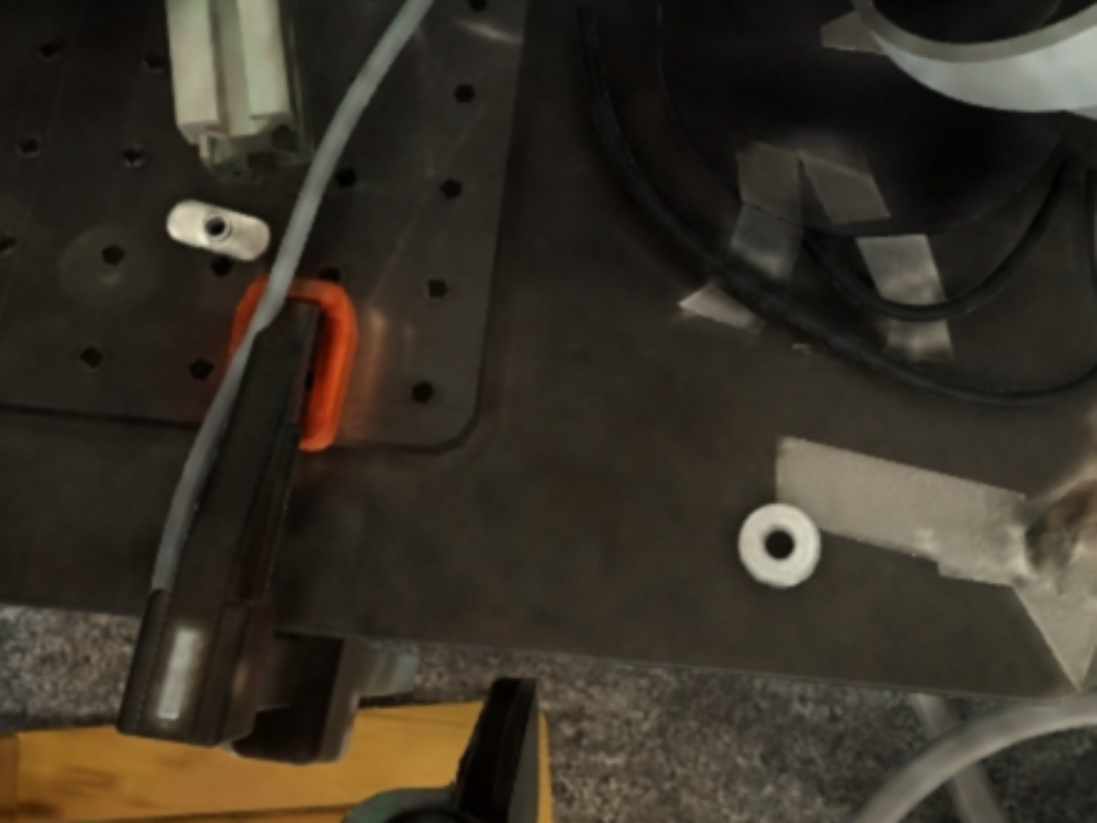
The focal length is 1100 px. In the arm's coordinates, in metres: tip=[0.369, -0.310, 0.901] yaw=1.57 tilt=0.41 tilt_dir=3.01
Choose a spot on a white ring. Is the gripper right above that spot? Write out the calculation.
White ring: pixel (801, 532)
Where the gripper would land: (597, 663)
Offset right in the picture: about 0.015 m
Offset up in the picture: about 0.037 m
Picture right, in the arm's axes = (cos(yaw), sin(yaw)) = (cos(1.57), sin(1.57)) = (0.001, 1.000)
Picture up, in the arm's axes = (-sin(yaw), cos(yaw)) = (-1.000, 0.001)
Move = offset right * picture right + offset up * picture up = 0.015 * (0.001, 1.000) + 0.037 * (-1.000, 0.001) = (-0.037, 0.015) m
New position = tip + move = (0.369, -0.310) + (-0.037, 0.015) = (0.332, -0.295) m
Length of the move = sqrt((-0.037)^2 + 0.015^2) = 0.040 m
Lined up (within 0.02 m)? 0.040 >= 0.02, so no
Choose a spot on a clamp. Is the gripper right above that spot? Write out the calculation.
Clamp: pixel (238, 699)
Where the gripper would land: (597, 663)
Offset right in the picture: about -0.102 m
Offset up in the picture: about -0.004 m
Picture right, in the arm's axes = (cos(yaw), sin(yaw)) = (cos(1.57), sin(1.57)) = (0.001, 1.000)
Picture up, in the arm's axes = (-sin(yaw), cos(yaw)) = (-1.000, 0.001)
Move = offset right * picture right + offset up * picture up = -0.102 * (0.001, 1.000) + (-0.004) * (-1.000, 0.001) = (0.004, -0.102) m
New position = tip + move = (0.369, -0.310) + (0.004, -0.102) = (0.373, -0.412) m
Length of the move = sqrt(0.004^2 + (-0.102)^2) = 0.102 m
Lined up (within 0.02 m)? 0.102 >= 0.02, so no
